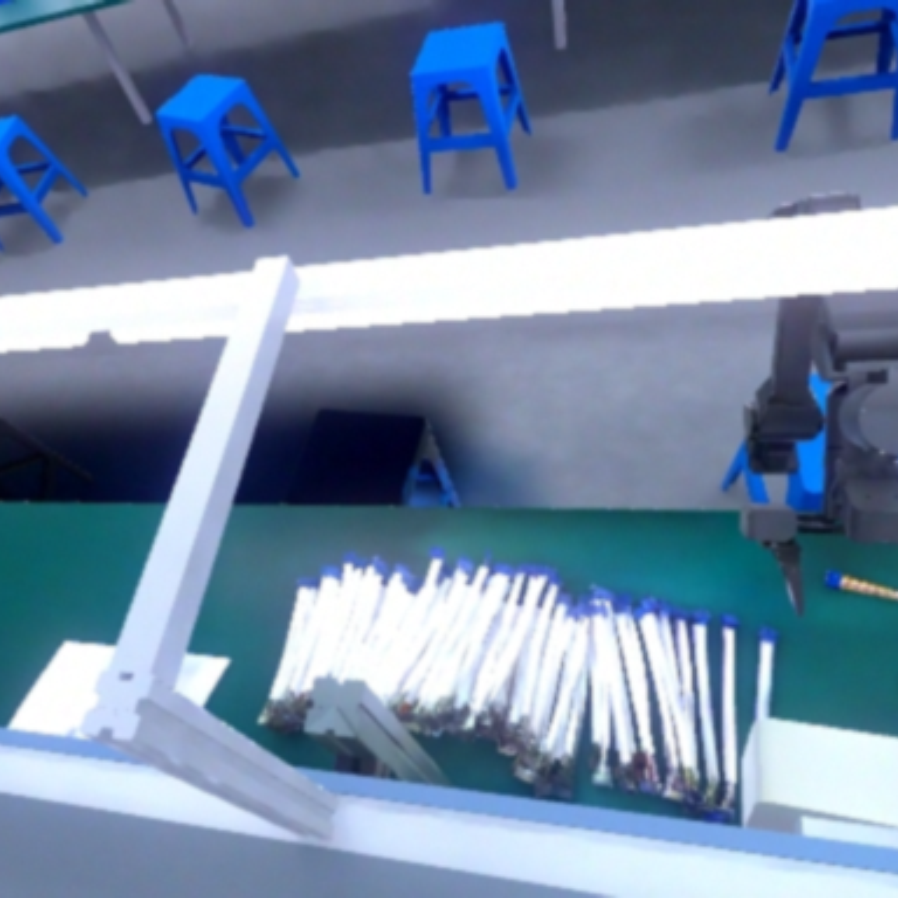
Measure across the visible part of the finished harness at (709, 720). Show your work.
Actual size ≈ 21.3 cm
Edges: (699, 610), (716, 787)
Apparent size = √((716 - 699)² + (787 - 610)²) = 178 px
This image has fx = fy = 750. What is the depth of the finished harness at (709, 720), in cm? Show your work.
Distance = focal length · actual size / apparent size = 750 · 21.3 / 178 = 89.7 cm
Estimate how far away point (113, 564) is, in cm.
131.6
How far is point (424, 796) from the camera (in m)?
0.558
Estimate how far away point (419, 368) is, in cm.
239.0
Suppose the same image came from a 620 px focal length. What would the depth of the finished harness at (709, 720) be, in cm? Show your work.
Distance = focal length · actual size / apparent size = 620 · 21.3 / 178 = 74.2 cm
